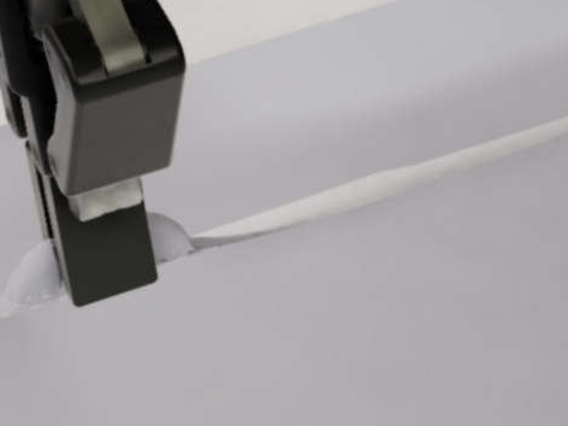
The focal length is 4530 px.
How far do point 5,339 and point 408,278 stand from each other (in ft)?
0.376

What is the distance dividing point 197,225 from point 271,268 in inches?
5.08

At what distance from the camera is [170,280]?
1270 mm

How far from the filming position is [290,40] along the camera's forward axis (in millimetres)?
1472

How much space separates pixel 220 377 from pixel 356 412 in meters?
0.039

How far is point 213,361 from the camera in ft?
4.126

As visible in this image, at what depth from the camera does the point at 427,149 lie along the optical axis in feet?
4.642

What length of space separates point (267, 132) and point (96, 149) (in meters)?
0.398

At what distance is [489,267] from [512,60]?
0.183m

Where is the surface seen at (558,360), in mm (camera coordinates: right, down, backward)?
(77, 41, -1262)

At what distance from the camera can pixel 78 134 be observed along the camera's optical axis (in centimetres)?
102.5

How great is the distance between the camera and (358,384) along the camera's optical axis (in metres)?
1.256

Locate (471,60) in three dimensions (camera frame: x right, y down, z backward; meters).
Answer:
(0.060, -0.049, -1.450)

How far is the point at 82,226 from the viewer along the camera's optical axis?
1089mm

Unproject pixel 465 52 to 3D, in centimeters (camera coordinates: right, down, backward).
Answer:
(5.8, -5.2, -145.4)

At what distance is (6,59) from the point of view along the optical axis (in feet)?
3.458

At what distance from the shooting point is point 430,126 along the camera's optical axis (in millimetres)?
1424
